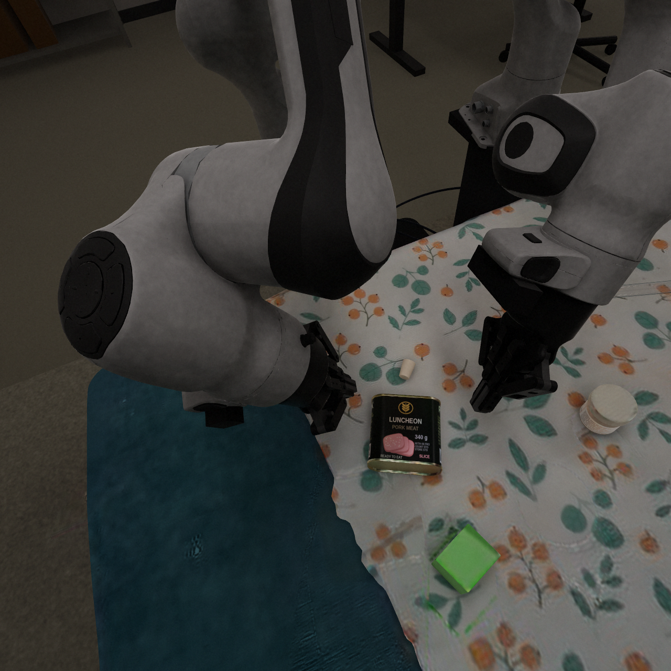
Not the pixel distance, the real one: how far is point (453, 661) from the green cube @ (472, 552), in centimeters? 11.5 centimetres
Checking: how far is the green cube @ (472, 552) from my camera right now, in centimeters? 47.7 centimetres
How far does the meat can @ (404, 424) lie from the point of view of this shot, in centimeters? 56.3 centimetres
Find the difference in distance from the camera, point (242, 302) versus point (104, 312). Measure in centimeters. 6.9 centimetres
